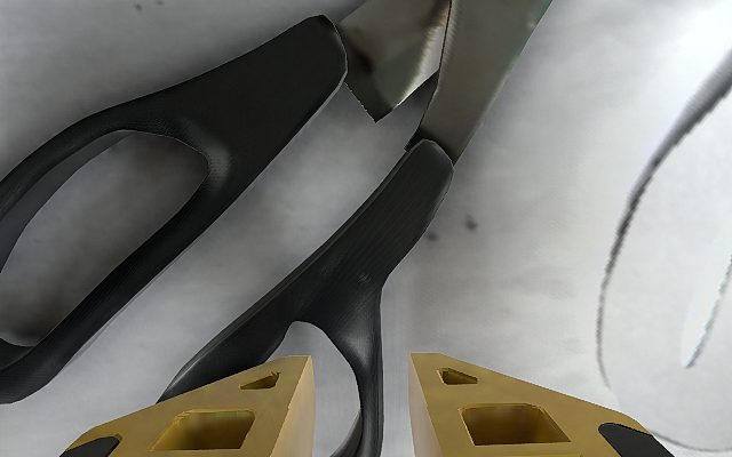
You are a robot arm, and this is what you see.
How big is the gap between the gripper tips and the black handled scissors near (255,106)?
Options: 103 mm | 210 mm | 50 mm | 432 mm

50 mm

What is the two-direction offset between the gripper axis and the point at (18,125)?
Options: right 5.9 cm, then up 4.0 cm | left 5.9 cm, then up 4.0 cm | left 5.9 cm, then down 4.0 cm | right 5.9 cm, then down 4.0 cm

left 5.9 cm, then up 4.0 cm

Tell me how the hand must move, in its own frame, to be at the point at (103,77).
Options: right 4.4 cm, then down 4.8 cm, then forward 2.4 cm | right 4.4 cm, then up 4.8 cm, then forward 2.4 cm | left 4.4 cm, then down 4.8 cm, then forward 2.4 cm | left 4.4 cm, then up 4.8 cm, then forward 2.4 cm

left 4.4 cm, then up 4.8 cm, then forward 2.4 cm

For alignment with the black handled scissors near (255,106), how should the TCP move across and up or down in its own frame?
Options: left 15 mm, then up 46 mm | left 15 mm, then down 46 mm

left 15 mm, then up 46 mm

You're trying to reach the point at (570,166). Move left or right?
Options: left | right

right

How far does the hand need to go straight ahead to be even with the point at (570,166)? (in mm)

18 mm

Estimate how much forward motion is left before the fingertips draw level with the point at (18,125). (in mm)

21 mm

